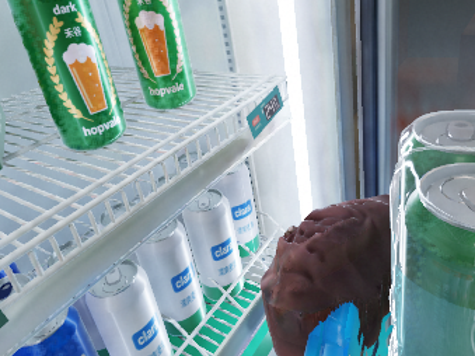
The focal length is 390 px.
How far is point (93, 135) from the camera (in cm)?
37.4
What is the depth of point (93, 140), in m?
0.376
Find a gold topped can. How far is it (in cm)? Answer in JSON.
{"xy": [59, 30], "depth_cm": 33.3}
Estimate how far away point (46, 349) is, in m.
0.358
